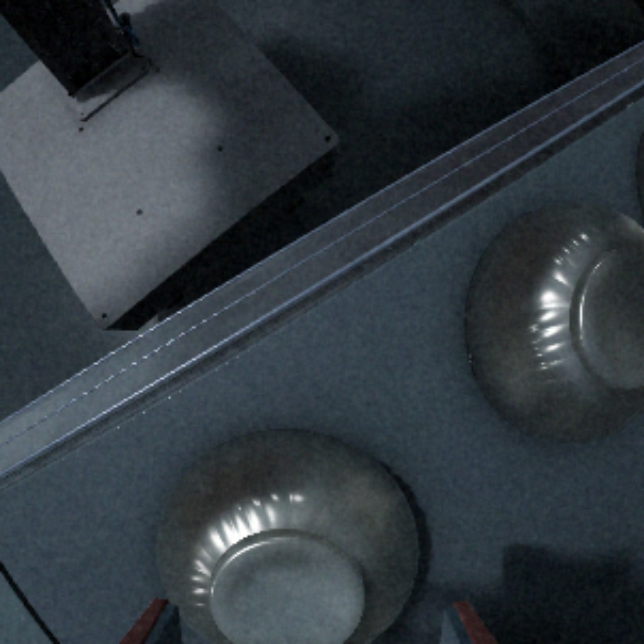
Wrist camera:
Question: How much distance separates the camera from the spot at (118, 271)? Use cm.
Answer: Roughly 86.2 cm.

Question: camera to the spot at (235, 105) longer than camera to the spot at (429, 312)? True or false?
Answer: True.

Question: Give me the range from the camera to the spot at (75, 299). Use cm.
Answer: Roughly 124.1 cm.

